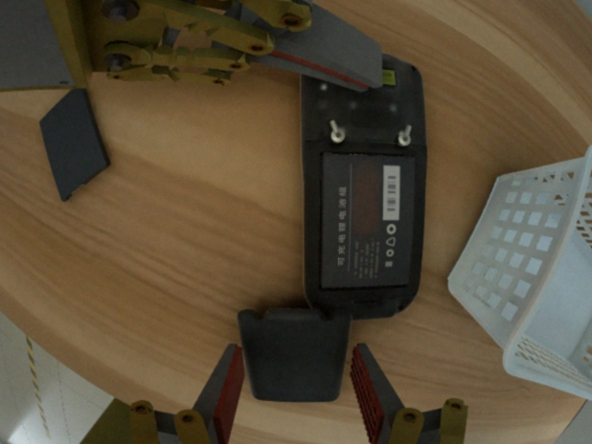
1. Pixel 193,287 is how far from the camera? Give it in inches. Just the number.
6.7
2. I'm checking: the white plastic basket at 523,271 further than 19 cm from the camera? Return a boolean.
False
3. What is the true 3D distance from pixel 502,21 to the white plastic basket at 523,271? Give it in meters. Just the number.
0.208
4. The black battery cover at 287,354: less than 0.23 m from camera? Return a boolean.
True
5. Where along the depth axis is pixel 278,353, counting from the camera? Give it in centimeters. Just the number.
15.5
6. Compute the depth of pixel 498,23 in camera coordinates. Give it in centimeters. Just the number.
14.9
